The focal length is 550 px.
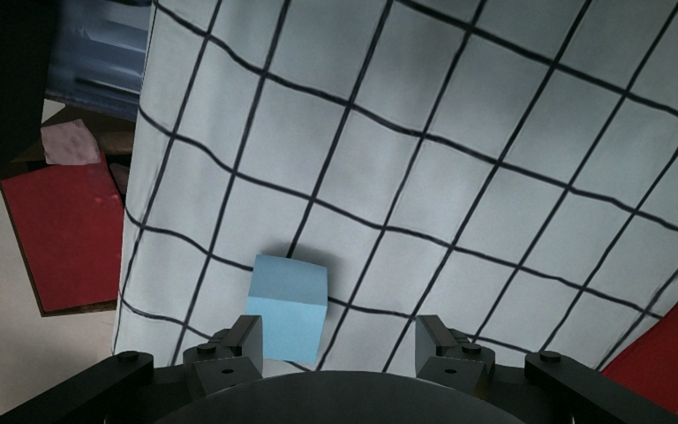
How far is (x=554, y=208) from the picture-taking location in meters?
0.269

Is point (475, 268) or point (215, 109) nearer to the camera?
point (215, 109)

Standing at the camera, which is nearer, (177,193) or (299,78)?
(299,78)

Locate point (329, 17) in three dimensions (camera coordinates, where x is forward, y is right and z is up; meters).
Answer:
(0.223, -0.004, 0.078)

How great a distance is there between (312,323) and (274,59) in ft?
0.384

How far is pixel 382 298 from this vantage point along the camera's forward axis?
0.936 feet

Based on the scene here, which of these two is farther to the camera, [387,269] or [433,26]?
[387,269]

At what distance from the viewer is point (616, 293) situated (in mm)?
292

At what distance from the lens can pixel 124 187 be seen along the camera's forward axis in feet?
2.583

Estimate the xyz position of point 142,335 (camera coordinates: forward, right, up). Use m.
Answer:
(0.297, -0.105, -0.066)

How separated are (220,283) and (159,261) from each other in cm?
3.3

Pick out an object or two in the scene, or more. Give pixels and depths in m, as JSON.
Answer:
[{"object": "light blue cube", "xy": [287, 335], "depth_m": 0.255}]

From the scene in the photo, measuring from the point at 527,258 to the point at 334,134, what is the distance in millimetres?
119

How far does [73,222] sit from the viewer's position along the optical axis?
760 millimetres

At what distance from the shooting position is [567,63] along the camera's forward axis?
23.2 centimetres

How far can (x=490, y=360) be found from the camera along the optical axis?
0.137 metres

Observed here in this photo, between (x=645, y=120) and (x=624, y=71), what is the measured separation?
0.027 metres

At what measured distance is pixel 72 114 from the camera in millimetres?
904
